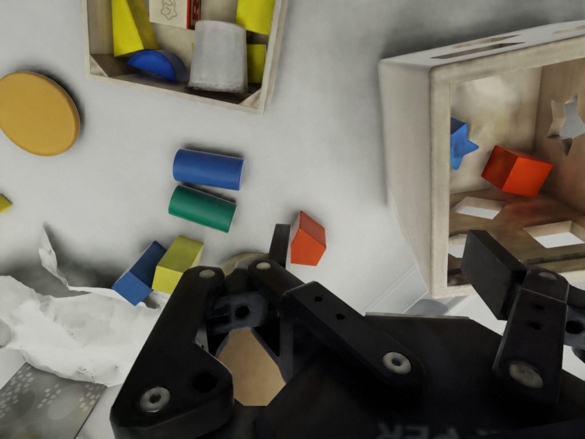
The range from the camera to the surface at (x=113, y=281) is 40.4 cm.
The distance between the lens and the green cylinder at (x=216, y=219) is 32.9 cm.
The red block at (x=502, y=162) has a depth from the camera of 29.2 cm.
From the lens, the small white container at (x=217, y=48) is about 24.1 cm away.
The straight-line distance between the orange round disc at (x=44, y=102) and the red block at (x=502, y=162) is 39.7 cm.
